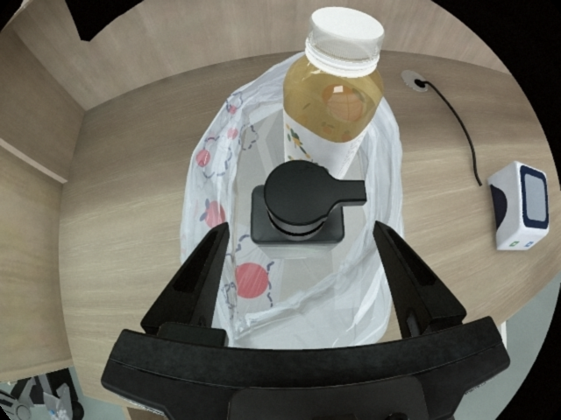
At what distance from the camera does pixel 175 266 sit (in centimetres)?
23.6

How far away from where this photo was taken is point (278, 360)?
1.82 inches

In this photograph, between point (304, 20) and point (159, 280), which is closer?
point (159, 280)

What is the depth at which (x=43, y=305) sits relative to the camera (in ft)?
0.620

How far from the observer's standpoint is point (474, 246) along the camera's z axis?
0.233m

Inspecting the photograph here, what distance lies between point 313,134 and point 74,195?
0.362 metres

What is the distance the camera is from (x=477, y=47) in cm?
29.6

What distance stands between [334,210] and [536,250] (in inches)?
16.20

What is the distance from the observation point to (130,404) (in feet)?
0.598

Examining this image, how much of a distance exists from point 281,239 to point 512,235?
305mm

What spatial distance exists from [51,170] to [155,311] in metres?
0.363

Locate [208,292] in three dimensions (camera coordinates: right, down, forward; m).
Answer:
(-0.029, 0.033, 0.087)

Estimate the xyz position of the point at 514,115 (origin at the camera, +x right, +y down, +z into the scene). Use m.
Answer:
(0.516, -0.207, 0.303)

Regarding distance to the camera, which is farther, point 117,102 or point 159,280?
point 117,102

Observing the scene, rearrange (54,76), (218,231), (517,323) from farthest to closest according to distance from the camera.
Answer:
(517,323), (54,76), (218,231)

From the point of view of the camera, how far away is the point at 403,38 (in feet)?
1.002

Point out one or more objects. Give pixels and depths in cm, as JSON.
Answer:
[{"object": "white block", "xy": [527, 185], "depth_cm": 18.8}, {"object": "drink bottle", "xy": [344, 97], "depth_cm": 11.4}]

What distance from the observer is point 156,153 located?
0.914ft
